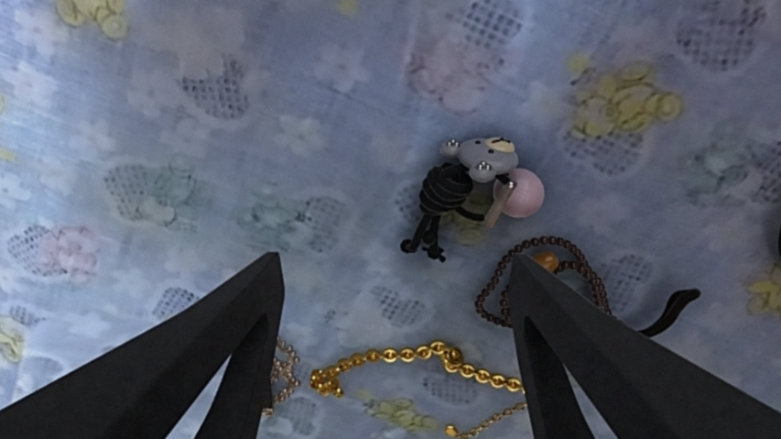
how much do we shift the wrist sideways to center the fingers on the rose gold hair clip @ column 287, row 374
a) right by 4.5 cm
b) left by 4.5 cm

b)

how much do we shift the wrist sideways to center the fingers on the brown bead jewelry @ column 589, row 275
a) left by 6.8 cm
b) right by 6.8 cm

b)

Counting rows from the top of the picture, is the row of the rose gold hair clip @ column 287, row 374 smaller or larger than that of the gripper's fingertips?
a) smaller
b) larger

b)

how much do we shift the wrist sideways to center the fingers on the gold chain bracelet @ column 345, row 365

left by 2.0 cm

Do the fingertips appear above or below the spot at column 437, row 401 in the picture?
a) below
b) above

b)

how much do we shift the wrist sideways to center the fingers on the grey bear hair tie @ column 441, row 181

right by 1.4 cm

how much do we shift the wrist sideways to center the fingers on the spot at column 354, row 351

left by 1.6 cm

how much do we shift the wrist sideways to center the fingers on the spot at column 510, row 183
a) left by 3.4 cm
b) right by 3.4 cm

b)

